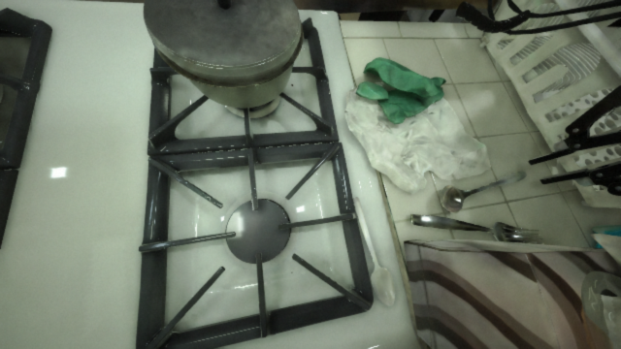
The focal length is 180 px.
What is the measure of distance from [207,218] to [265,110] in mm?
189

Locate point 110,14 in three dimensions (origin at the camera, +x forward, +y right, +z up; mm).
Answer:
(290, -317, 254)

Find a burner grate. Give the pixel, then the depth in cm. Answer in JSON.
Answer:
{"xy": [158, 119], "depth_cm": 25.0}

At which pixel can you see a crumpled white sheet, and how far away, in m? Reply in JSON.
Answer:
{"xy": [412, 141], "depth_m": 0.282}

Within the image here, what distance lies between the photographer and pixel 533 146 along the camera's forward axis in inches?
12.54

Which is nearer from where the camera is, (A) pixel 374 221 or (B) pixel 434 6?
(A) pixel 374 221

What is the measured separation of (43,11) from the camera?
0.28 meters

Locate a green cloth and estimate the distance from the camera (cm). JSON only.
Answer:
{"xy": [406, 102], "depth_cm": 29.0}

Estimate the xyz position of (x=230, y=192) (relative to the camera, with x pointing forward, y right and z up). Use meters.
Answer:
(0.268, -0.117, -0.026)

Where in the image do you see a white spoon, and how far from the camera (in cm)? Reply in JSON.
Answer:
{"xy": [382, 279], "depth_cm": 24.0}

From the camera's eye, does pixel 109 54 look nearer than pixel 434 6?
Yes

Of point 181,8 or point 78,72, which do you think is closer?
point 181,8

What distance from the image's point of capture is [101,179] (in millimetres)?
228

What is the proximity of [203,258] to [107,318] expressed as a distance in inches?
3.87

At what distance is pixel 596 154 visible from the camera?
31.4 cm

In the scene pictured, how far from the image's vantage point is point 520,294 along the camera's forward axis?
121mm

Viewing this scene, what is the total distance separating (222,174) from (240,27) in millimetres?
185

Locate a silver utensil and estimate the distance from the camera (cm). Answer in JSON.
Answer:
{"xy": [453, 206], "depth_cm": 26.2}

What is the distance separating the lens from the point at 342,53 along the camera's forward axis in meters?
0.33

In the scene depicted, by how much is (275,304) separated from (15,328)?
257mm

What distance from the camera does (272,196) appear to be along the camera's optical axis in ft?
0.89

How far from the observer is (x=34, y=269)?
19.8cm
